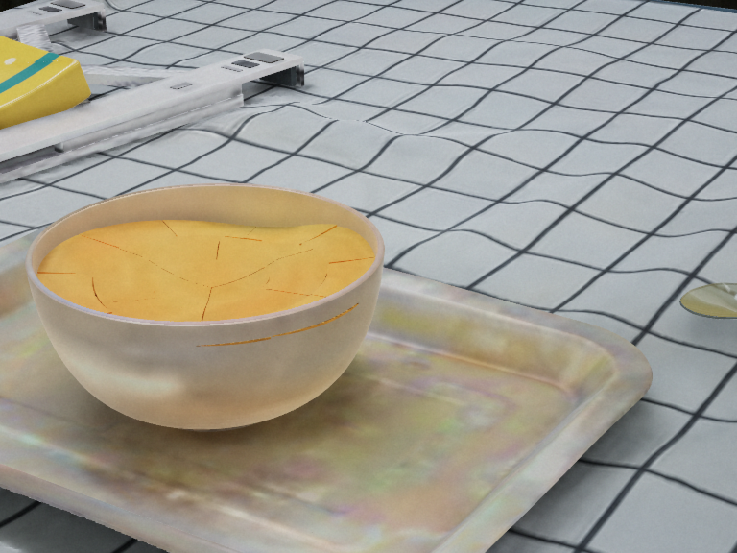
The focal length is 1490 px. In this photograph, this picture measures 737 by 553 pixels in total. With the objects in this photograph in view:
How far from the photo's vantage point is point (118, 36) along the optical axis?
95.4 centimetres

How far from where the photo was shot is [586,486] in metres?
0.46

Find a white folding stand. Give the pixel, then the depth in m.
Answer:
(120, 125), 0.751 m

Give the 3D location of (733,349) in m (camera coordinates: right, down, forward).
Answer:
(0.134, 0.027, 0.545)

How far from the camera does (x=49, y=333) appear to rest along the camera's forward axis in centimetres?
46.8

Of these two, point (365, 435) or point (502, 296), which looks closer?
point (365, 435)

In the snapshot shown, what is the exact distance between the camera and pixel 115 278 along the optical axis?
0.49m

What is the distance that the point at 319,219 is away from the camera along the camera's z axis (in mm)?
528

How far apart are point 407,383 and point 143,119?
0.30 m

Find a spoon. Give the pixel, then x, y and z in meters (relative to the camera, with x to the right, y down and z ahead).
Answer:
(706, 306), at (0.128, 0.011, 0.562)

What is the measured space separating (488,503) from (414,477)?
40 millimetres

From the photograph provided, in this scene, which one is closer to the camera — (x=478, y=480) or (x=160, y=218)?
(x=478, y=480)

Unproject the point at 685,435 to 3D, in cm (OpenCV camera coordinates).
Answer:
(10.5, 5.2, 49.0)

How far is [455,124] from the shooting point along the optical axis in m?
0.79

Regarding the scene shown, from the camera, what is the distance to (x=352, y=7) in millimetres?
1011

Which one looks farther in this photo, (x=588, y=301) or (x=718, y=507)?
(x=588, y=301)

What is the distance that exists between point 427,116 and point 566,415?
333 mm

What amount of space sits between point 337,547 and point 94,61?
53.8 cm

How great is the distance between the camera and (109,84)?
2.672 feet
